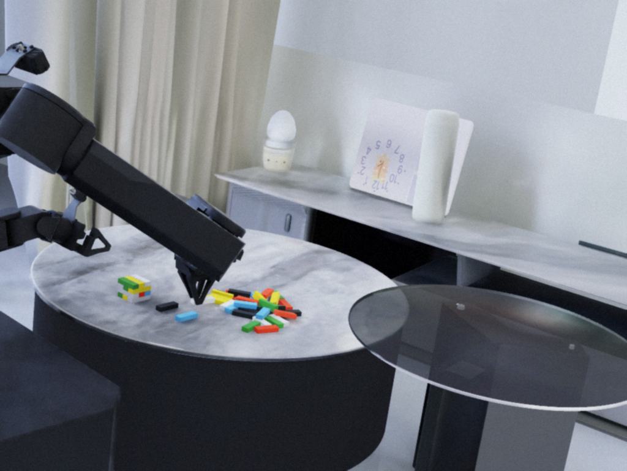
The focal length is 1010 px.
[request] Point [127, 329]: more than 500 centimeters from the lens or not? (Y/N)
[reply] N
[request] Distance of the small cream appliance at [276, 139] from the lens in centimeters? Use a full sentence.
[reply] The camera sees the small cream appliance at [276, 139] at a depth of 335 centimeters.
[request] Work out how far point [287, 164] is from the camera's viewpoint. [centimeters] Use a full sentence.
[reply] Relative to the camera, point [287, 164] sits at a depth of 338 centimeters.
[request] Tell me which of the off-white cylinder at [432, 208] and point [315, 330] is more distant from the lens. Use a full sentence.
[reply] Ranking the off-white cylinder at [432, 208] and point [315, 330] by depth, the farther comes out as the off-white cylinder at [432, 208].
